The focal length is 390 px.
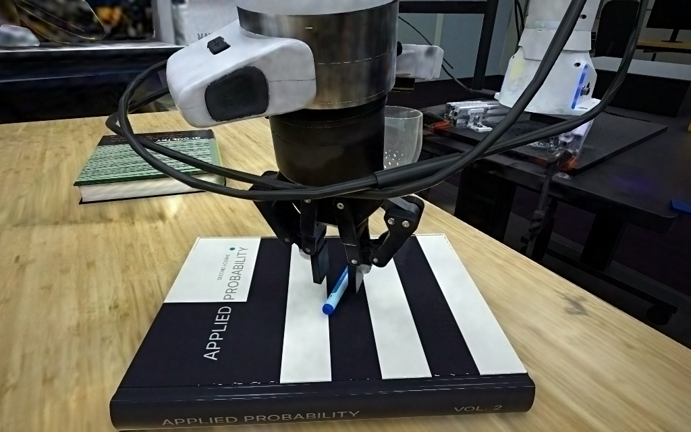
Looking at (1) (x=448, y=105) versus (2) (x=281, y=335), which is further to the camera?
(1) (x=448, y=105)

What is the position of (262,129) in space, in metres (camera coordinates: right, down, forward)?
(-0.195, -0.203, 0.926)

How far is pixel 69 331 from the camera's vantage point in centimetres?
33.7

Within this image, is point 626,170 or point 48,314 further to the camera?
point 626,170

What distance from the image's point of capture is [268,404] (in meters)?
0.258

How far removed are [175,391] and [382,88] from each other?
0.233 metres

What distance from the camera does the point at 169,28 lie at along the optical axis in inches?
52.14

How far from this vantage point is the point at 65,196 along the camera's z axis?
569mm

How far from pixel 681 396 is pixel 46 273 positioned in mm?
585

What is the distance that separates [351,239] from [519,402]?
0.164 m

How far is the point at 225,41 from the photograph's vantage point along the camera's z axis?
8.14 inches

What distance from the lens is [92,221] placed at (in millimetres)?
506

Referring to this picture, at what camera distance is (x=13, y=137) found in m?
0.800

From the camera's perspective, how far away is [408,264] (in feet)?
1.314

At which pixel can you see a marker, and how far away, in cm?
(341, 283), 35.3 cm

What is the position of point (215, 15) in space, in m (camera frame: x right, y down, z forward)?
(-0.436, -0.674, 1.316)

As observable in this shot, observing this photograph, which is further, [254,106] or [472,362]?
[472,362]

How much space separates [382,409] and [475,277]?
211 mm
